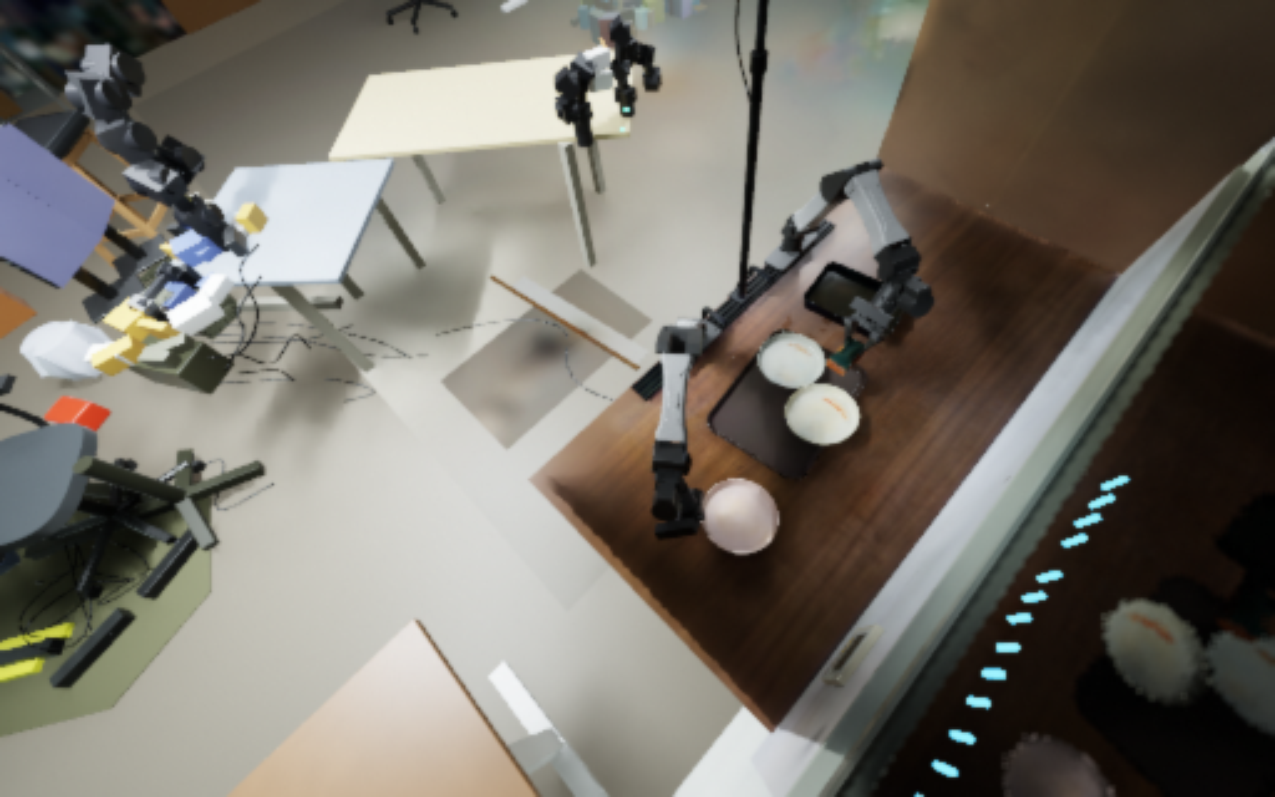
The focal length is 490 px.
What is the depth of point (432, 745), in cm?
105.4
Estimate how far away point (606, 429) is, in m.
1.371
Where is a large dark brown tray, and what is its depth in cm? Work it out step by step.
Position in the image: (760, 429)
Edge pixels: (730, 386), (818, 456)
Span in the image = √((818 − 730)² + (456 − 386)²) = 112 px
Real span ≈ 30.2 cm
Depth = focal length × real span / span in the image = 490 × 30.2 / 112 = 132.1 cm
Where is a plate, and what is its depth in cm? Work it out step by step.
Position in the image: (800, 354)
Edge pixels: (757, 361), (824, 361)
Span in the image = 824 − 757 = 67 px
Real span ≈ 18.9 cm
Depth = focal length × real span / span in the image = 490 × 18.9 / 67 = 138.2 cm
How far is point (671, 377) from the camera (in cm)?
99.9
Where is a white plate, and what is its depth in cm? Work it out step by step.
Position in the image: (748, 516)
Edge pixels: (740, 478), (740, 552)
Span in the image = 552 − 478 = 74 px
Real span ≈ 18.1 cm
Depth = focal length × real span / span in the image = 490 × 18.1 / 74 = 119.9 cm
